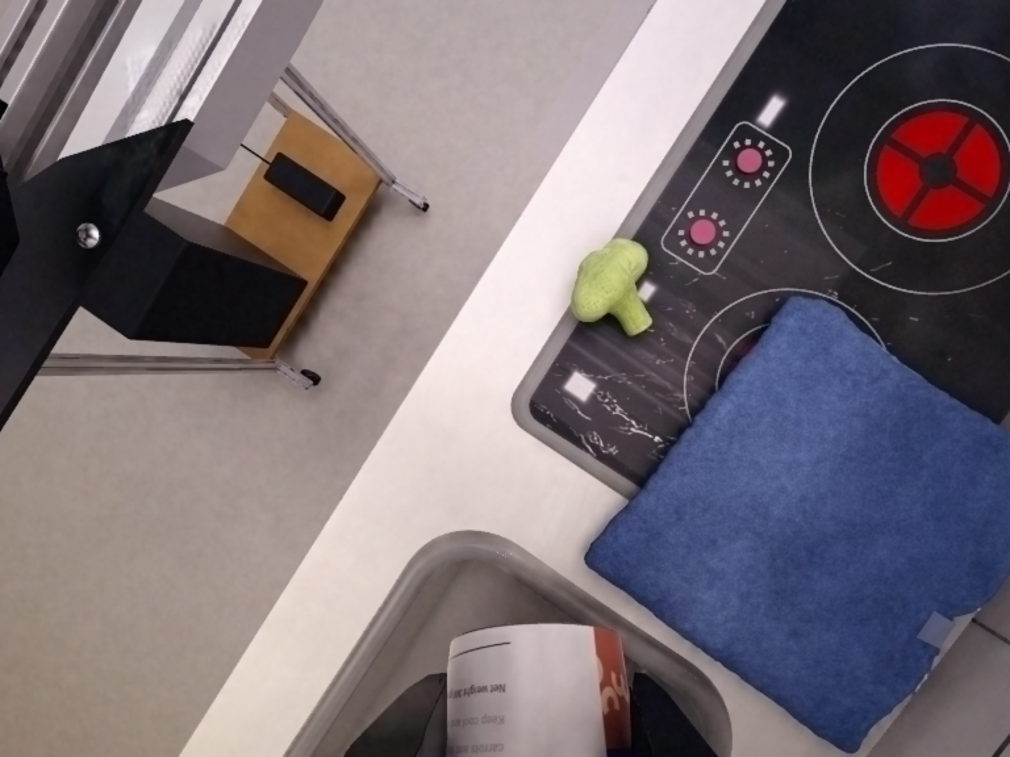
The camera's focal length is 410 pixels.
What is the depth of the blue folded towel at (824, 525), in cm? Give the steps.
Physical size: about 14.8 cm
Edge pixels: (722, 664), (930, 383)
Apparent size = sqrt((930 - 722)^2 + (664 - 383)^2) = 350 px
Depth = focal length * physical size / apparent size = 410 * 14.8 / 350 = 17.3 cm
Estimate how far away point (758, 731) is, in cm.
19.7
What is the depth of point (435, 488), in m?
0.20
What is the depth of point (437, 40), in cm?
87.6
